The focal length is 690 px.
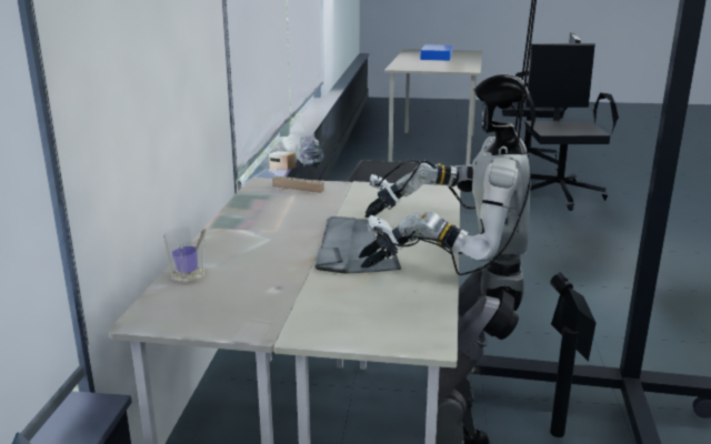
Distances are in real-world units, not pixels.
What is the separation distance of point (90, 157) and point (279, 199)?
0.757 metres

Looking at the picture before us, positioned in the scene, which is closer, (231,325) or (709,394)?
(231,325)

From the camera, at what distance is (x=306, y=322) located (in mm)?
1614

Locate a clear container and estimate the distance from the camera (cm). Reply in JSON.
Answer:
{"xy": [184, 263], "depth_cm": 177.4}

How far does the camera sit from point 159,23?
2191 mm

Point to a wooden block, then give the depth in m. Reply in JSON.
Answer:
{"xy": [282, 181], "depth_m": 2.515}

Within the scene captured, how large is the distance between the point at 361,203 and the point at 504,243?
63.2 centimetres

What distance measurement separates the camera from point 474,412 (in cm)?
254.8

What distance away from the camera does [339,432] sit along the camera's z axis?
2.443 metres

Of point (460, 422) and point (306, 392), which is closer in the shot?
point (306, 392)

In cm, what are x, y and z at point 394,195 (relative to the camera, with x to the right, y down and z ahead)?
(12.3, -8.1, 216.0)

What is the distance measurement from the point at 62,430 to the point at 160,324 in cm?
38.6

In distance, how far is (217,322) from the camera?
161.0cm

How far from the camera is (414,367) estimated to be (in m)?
2.819

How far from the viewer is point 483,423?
2.489m

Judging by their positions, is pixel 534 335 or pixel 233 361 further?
pixel 534 335

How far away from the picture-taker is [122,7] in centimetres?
193.2

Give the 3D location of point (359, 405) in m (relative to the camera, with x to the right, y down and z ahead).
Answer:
(0.014, 0.685, 2.586)

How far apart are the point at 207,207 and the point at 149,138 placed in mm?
619
